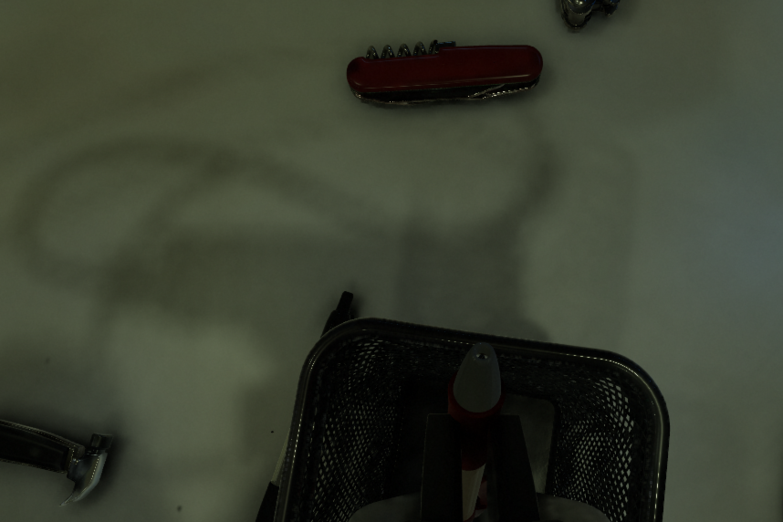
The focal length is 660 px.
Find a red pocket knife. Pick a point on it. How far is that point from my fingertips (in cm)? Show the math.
Where the fingertips would meet: at (473, 457), depth: about 14.2 cm
Red pocket knife: at (464, 70), depth: about 30.4 cm
Forward = object depth - fingertip depth = 30.4 - 14.2 = 16.2 cm
Right of the fingertips: about 0.1 cm
Down from the fingertips: about -13.0 cm
Straight-line distance = sqrt(forward^2 + right^2 + down^2) = sqrt(16.2^2 + 0.1^2 + (-13.0)^2) = 20.8 cm
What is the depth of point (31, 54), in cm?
33.3
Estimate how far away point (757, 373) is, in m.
0.293
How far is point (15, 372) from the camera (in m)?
0.307
